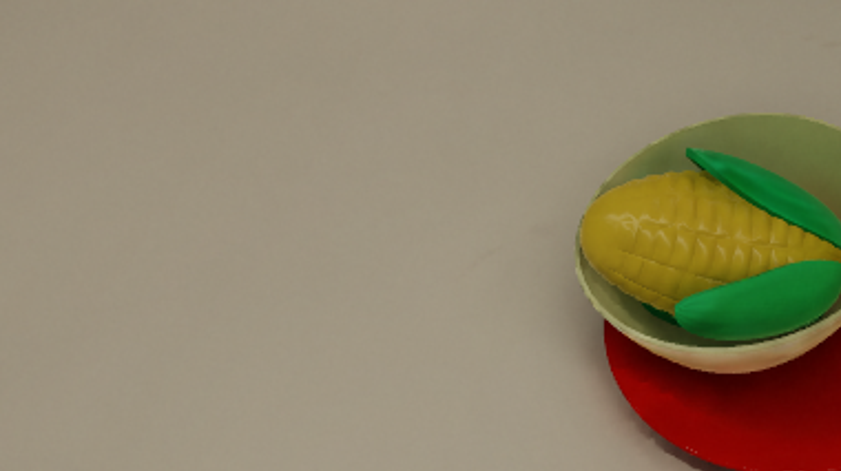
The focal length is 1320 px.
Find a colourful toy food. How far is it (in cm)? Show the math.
Location: (680, 246)
Edges: (608, 191), (831, 302)
Size in the image = sqrt((831 - 608)**2 + (302 - 191)**2) = 249 px
Actual size ~ 6.3 cm
Distance from the camera = focal length * actual size / size in the image = 1320 * 6.3 / 249 = 33.4 cm
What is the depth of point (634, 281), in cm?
32.9
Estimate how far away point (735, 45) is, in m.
0.418
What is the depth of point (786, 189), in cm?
33.1
